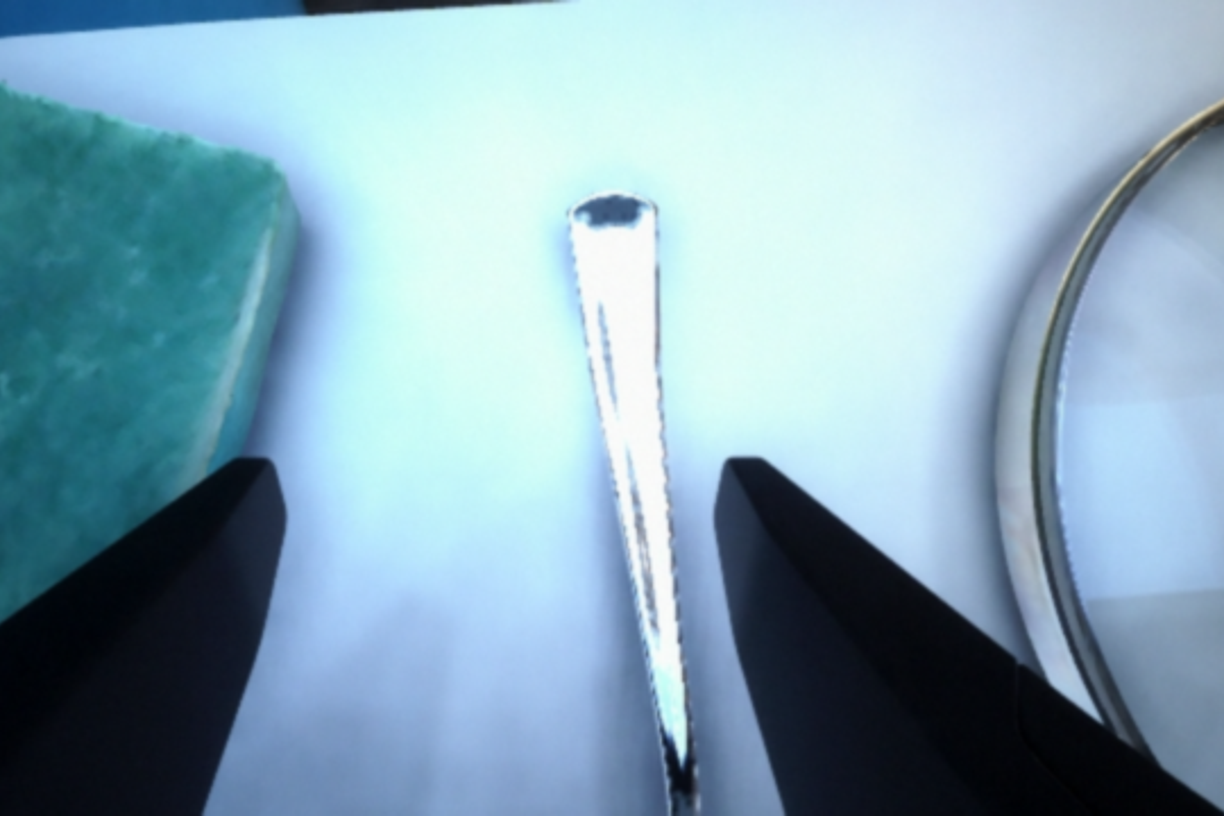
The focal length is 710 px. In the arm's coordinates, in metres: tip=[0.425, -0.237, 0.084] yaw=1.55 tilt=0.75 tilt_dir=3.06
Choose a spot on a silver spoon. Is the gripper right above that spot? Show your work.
Silver spoon: at (622, 381)
Where the gripper would land: (495, 496)
Error right in the picture: about 0.023 m
Error up in the picture: about 0.020 m
Picture right, in the arm's axes = (cos(yaw), sin(yaw)) = (cos(1.55), sin(1.55)) = (0.021, 1.000)
Picture up, in the arm's axes = (-sin(yaw), cos(yaw)) = (-1.000, 0.021)
Move = error right * picture right + error up * picture up = 0.023 * (0.021, 1.000) + 0.020 * (-1.000, 0.021) = (-0.020, 0.023) m
Target = tip + move = (0.425, -0.237) + (-0.020, 0.023) = (0.405, -0.214) m
Length of the move = sqrt((-0.020)^2 + 0.023^2) = 0.030 m
Lined up (within 0.02 m)? 0.030 >= 0.02, so no
